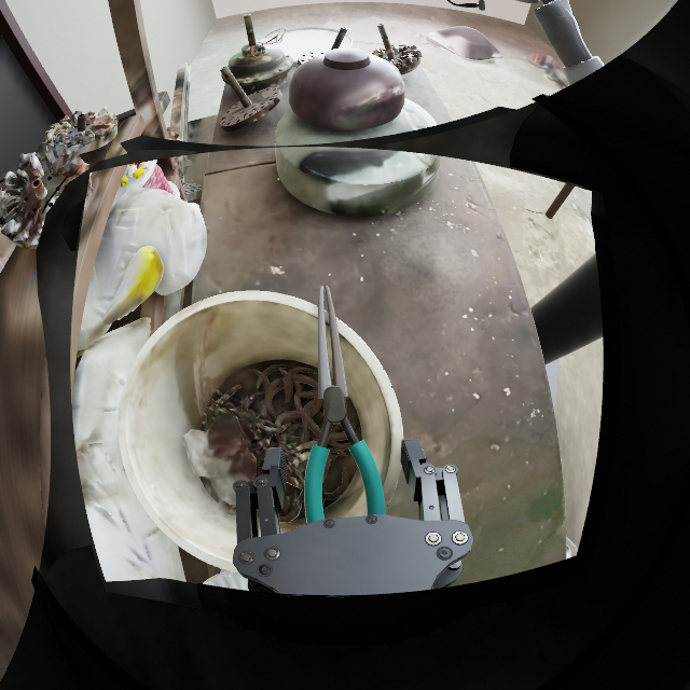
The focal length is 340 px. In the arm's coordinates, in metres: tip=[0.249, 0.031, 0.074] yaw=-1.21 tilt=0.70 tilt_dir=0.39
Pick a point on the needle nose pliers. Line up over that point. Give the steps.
Needle nose pliers: pixel (362, 453)
Going straight down, the gripper lands at: (343, 448)
Offset right in the picture ≈ 0.012 m
Offset up in the picture ≈ -0.002 m
Picture right, in the arm's axes = (cos(yaw), sin(yaw)) = (cos(-1.21), sin(-1.21)) = (0.353, -0.936)
Picture up, in the arm's axes = (-sin(yaw), cos(yaw)) = (0.936, 0.353)
Move = offset right × picture right + offset up × picture up = 0.012 × (0.353, -0.936) + (-0.002) × (0.936, 0.353) = (0.002, -0.012) m
Target = tip + move = (0.249, 0.031) + (0.002, -0.012) = (0.251, 0.019) m
Length of the move = √(0.002² + (-0.012)²) = 0.012 m
Already lined up (within 0.02 m)? 0.012 < 0.02, so yes
